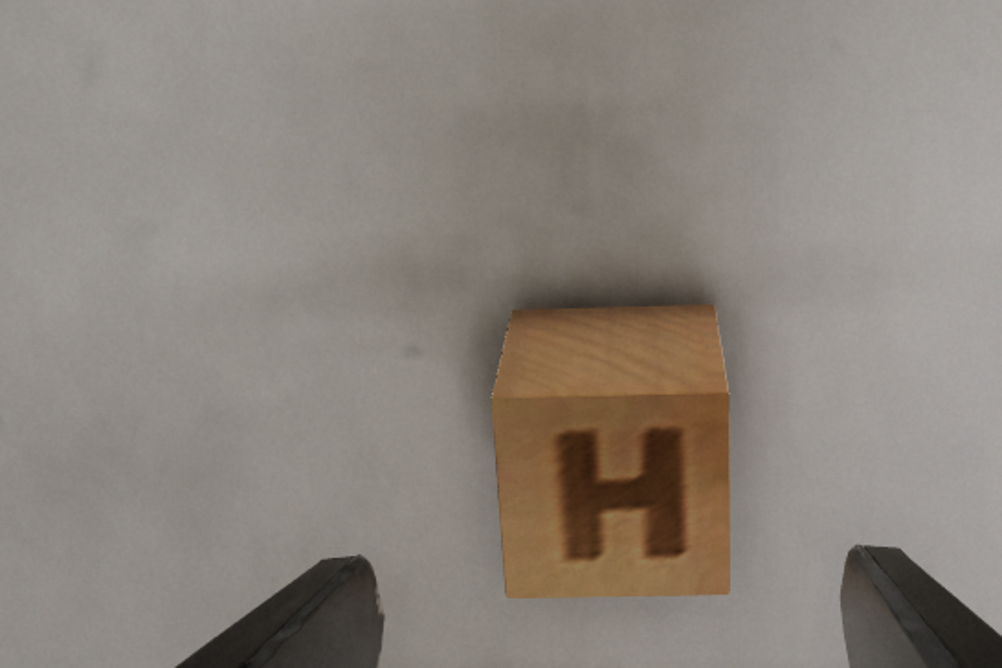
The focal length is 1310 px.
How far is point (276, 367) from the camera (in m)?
0.19
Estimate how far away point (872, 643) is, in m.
0.12
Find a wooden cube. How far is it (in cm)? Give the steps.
Pixel: (577, 512)
Endpoints: (609, 306), (613, 596)
Apparent size = √((613 − 609)² + (596 − 306)²) = 290 px
True size ≈ 4.0 cm
Distance = focal length × true size / apparent size = 1310 × 4.0 / 290 = 18.1 cm
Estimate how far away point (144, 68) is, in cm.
17.9
